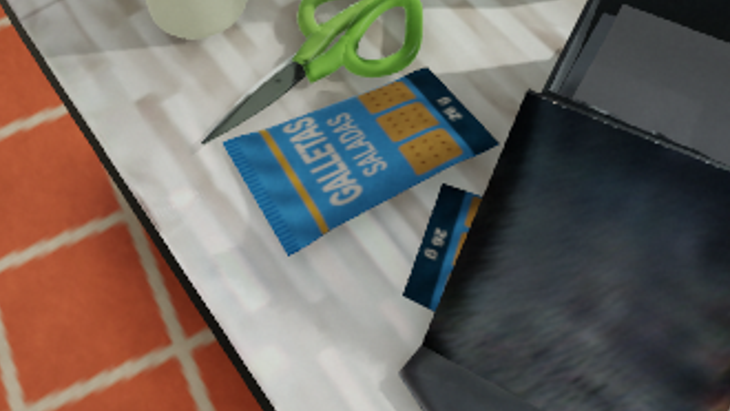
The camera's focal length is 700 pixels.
(1) The green handled scissors and the black box: which of them is farther from the lens?
Solution: green handled scissors
(2) How much is the distance from the blue cracker packet at pixel x=343, y=182 to the green handled scissors at pixel x=324, y=62 (centimetres)? Just the number.
Solution: 7.0
(3) What's the camera depth reading for the blue cracker packet at pixel x=343, y=182 (centimetres)? Just the number.
Solution: 32.1
(4) Determine the length of the blue cracker packet at pixel x=343, y=182. (in centimetres) Just the number.
Solution: 11.1
